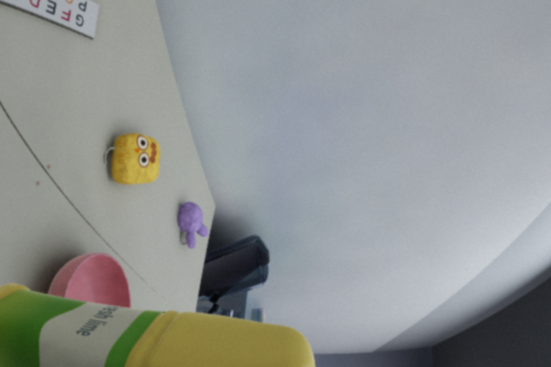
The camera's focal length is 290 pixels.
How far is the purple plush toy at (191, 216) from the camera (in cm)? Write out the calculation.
Actual size: about 9.8 cm
Edge pixels: (189, 201), (195, 244)
Size in pixels = sqrt((195 - 189)^2 + (244 - 201)^2) = 43 px
Distance = focal length * actual size / size in pixels = 290 * 9.8 / 43 = 66.1 cm
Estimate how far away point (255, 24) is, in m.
0.48
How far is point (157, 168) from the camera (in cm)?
44.2
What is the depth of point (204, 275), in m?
1.00
